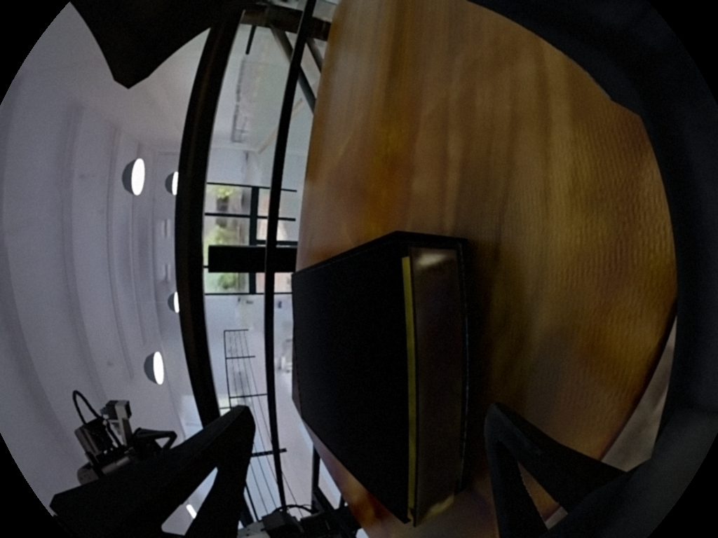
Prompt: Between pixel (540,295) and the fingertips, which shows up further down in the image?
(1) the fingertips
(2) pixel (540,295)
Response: (1)

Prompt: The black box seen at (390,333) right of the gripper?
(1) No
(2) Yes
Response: (2)

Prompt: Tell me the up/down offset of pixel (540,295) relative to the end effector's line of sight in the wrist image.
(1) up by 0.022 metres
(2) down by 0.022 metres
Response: (1)

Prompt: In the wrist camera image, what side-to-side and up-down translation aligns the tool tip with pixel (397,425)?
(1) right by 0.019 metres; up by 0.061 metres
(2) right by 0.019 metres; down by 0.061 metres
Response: (2)

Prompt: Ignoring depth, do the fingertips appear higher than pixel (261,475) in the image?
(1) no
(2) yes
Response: (2)

